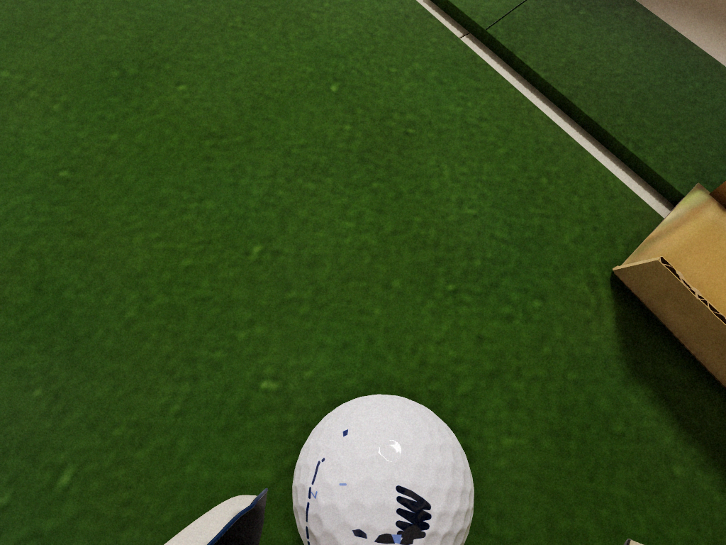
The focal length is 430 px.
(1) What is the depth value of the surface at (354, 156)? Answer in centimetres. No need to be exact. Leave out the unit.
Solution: 17
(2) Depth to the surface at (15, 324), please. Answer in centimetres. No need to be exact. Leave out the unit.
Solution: 14
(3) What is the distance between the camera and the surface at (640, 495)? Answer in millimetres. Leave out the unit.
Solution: 122
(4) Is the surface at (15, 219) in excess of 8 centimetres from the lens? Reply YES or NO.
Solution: YES.
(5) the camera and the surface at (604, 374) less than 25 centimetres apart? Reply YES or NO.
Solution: YES.
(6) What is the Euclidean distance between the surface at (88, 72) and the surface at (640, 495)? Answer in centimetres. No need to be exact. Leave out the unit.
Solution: 26
